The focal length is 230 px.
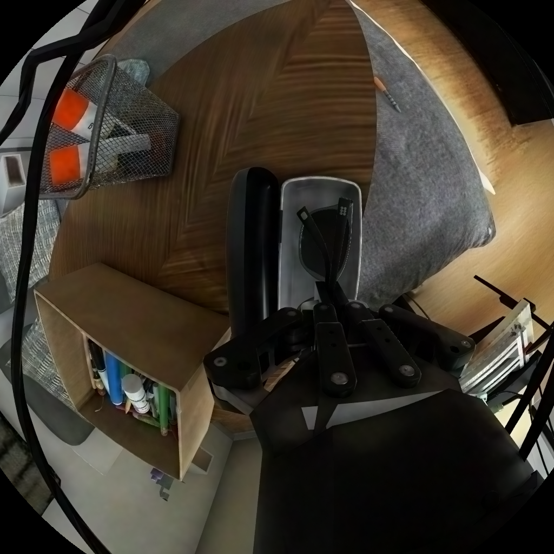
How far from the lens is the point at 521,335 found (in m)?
0.32

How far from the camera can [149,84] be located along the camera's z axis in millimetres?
509

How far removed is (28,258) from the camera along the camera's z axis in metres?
0.04

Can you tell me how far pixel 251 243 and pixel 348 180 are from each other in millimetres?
86

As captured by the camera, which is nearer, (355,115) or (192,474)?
(355,115)

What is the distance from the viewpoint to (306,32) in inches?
4.92

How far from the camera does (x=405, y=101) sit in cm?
47.8

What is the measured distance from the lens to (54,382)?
0.55m

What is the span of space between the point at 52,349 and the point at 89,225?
6.57 inches

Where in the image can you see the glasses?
(328, 266)

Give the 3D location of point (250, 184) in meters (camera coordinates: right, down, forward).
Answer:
(-0.018, -0.061, 0.144)

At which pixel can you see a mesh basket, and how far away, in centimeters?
[63, 193], 9.6 centimeters

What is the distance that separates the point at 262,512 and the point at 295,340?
90 mm

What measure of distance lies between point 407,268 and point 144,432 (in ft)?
2.41

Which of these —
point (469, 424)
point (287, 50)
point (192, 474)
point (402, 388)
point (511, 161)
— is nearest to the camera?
point (469, 424)

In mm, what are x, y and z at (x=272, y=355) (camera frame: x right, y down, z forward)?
(-2, 37, 106)

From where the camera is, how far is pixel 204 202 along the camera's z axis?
0.637 feet

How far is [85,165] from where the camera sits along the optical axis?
0.12 m

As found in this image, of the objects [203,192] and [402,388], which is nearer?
[402,388]
